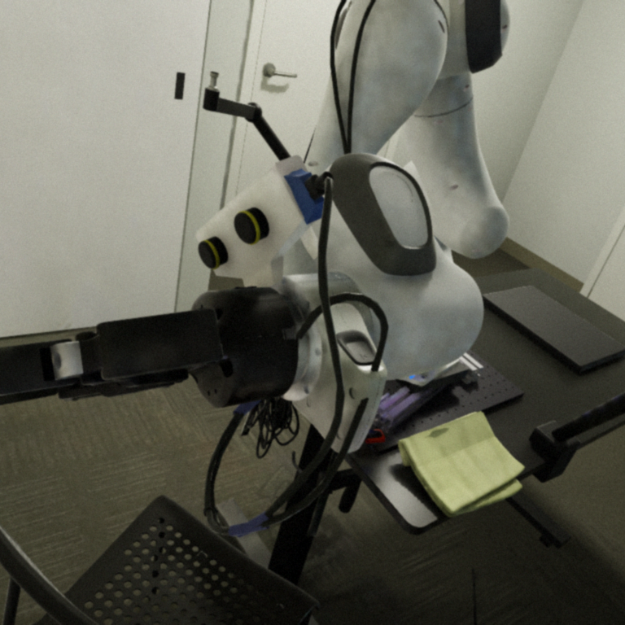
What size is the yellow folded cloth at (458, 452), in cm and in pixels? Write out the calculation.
True size ≈ 15.9 cm
Edges: (447, 422), (479, 507)
Size in the image = √((479 - 447)² + (507 - 422)²) = 91 px
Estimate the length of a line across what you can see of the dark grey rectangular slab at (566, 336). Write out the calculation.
True size ≈ 34.2 cm
Edges: (498, 292), (604, 362)
Size in the image = √((604 - 498)² + (362 - 292)²) = 127 px
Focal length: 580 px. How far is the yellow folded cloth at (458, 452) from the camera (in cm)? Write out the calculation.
Depth = focal length · true size / size in the image = 580 · 15.9 / 91 = 101.3 cm
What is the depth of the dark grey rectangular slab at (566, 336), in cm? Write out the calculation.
Depth = focal length · true size / size in the image = 580 · 34.2 / 127 = 156.2 cm
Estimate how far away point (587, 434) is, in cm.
123.8
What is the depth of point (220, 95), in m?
2.102
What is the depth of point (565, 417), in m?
1.274
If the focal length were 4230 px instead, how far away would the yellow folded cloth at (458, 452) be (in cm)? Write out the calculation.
Depth = focal length · true size / size in the image = 4230 · 15.9 / 91 = 739.1 cm
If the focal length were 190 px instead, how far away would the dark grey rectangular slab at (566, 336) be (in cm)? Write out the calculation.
Depth = focal length · true size / size in the image = 190 · 34.2 / 127 = 51.2 cm
